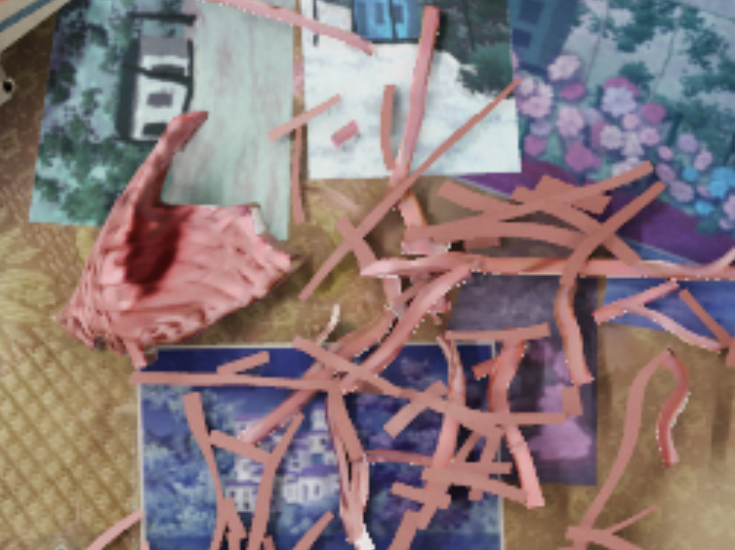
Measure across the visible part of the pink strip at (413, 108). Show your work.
Actual span: about 9.6 cm
Edge pixels: (397, 186), (435, 9)
Span in pixels = sqrt((435 - 397)^2 + (186 - 9)^2) = 181 px
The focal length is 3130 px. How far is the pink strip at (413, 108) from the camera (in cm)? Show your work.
Distance = focal length * actual span / span in pixels = 3130 * 9.6 / 181 = 166.0 cm
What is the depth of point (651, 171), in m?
1.58
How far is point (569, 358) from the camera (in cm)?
154.2
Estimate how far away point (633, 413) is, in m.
1.52
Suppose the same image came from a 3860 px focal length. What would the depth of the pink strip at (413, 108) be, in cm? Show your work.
Distance = focal length * actual span / span in pixels = 3860 * 9.6 / 181 = 204.7 cm
